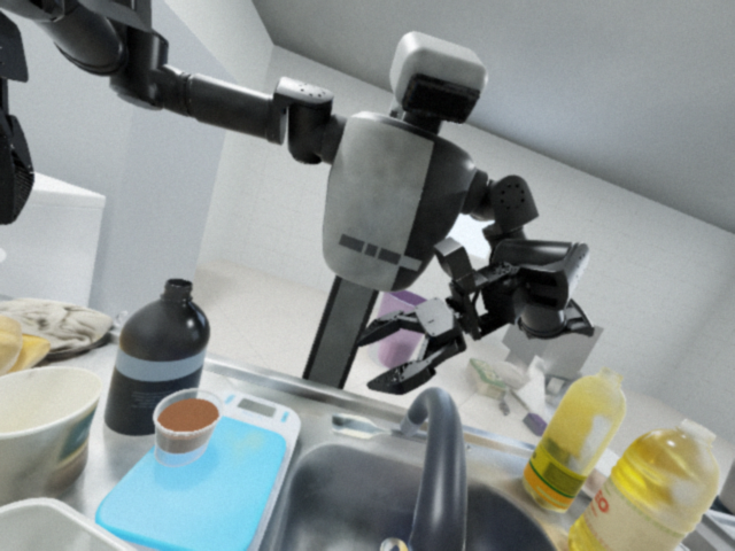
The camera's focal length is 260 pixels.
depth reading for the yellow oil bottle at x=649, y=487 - 31.0 cm.
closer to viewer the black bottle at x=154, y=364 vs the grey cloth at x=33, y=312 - The black bottle.
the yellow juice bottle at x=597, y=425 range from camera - 38.8 cm.
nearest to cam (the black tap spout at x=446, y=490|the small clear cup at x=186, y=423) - The black tap spout.
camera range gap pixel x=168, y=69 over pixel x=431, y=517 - 37.7 cm.
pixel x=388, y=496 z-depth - 41.9 cm.
